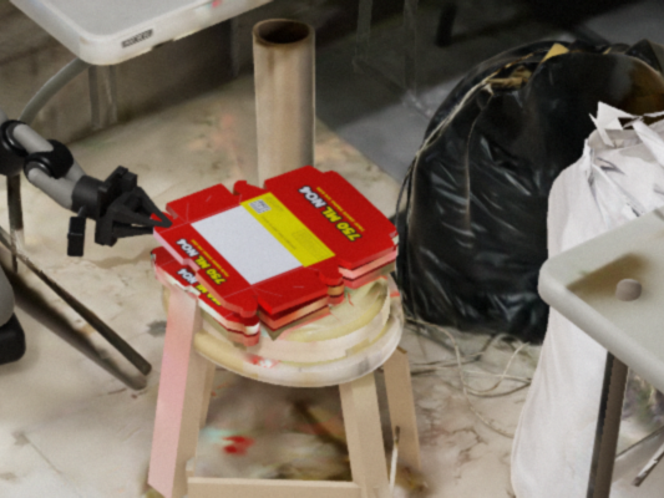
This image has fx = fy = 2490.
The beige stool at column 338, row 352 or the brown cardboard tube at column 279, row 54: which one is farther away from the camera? The brown cardboard tube
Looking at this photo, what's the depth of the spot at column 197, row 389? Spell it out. Three hundred fifty-five centimetres
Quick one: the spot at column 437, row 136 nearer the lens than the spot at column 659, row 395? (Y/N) N
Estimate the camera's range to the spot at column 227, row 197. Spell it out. Three hundred fifty-five centimetres
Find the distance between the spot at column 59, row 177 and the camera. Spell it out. Three hundred fifty centimetres
